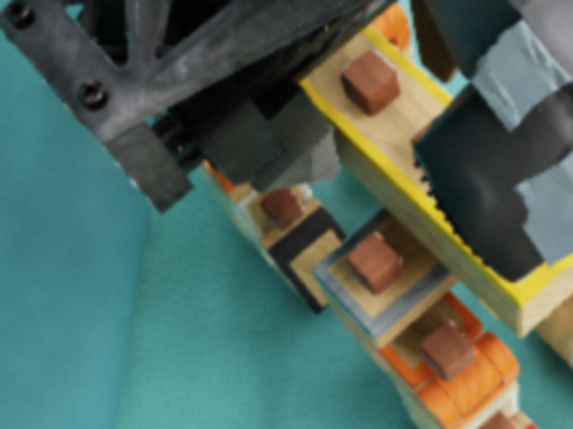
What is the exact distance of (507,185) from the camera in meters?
0.120

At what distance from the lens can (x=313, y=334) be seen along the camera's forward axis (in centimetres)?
41.1

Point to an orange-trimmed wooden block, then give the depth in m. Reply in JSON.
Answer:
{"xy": [435, 345], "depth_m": 0.285}

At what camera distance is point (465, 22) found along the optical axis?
13.4cm

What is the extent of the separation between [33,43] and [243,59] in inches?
1.81

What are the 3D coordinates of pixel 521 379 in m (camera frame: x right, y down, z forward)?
(0.098, 0.069, 0.380)

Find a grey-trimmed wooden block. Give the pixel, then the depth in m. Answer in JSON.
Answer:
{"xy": [377, 267], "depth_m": 0.284}

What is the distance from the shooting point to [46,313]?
39.5 centimetres

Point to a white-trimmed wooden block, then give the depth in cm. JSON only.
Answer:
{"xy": [566, 345], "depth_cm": 36.1}

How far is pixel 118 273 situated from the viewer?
16.95 inches

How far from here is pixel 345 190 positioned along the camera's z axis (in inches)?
17.28

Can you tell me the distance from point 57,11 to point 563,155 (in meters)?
0.124

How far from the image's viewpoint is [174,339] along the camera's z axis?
1.397ft

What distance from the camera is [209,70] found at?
0.625ft

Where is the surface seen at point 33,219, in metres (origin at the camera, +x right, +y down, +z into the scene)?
(-0.104, 0.003, 0.398)
